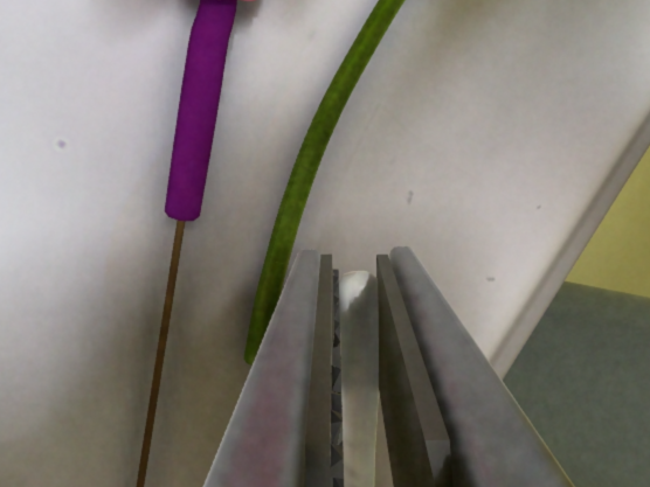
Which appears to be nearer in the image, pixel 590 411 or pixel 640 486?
pixel 640 486

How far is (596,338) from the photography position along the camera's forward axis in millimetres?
340

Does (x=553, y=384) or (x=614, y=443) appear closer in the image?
(x=614, y=443)

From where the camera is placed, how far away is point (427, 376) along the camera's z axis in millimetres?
49

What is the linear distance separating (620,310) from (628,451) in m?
0.10

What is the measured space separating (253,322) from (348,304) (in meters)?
0.07

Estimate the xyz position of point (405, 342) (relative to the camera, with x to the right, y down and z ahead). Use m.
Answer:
(0.009, 0.011, 0.055)

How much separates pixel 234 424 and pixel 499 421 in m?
0.02

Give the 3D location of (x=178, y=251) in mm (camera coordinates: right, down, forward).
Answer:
(-39, 2, 133)

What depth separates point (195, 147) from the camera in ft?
0.42

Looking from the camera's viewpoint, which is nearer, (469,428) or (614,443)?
(469,428)

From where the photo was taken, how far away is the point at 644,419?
0.29 m

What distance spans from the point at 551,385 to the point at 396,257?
0.32 meters

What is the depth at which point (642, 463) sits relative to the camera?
0.28m

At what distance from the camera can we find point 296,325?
0.06m

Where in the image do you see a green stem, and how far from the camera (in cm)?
(305, 168), 14.8 cm

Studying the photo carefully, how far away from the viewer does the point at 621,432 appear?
29.8 centimetres

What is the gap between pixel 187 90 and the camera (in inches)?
4.96
